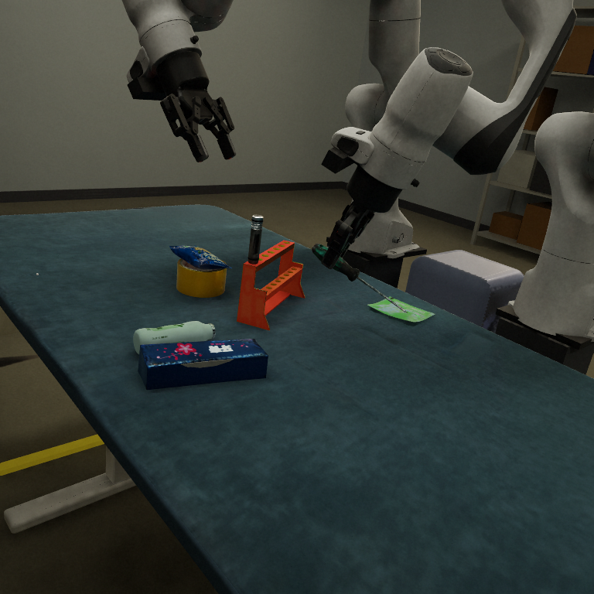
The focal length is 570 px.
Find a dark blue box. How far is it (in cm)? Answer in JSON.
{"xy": [217, 368], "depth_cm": 74.5}
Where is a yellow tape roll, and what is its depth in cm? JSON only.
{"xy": [199, 287], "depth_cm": 100.3}
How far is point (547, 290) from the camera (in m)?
1.05
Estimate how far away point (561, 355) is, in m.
1.03
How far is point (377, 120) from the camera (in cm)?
130.1
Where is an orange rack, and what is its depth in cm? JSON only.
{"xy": [258, 299], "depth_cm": 91.0}
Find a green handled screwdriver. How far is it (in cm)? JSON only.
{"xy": [343, 267], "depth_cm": 91.6}
